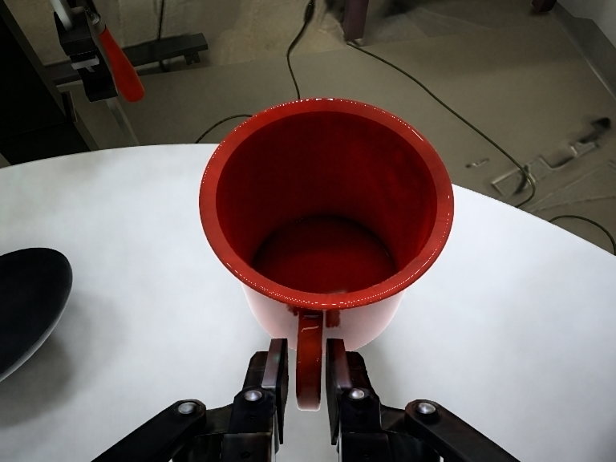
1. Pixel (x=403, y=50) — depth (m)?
1.466
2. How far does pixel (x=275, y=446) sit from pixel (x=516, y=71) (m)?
1.569
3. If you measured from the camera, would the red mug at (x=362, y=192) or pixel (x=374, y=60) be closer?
red mug at (x=362, y=192)
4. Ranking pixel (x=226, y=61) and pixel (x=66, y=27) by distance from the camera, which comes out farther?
pixel (x=226, y=61)
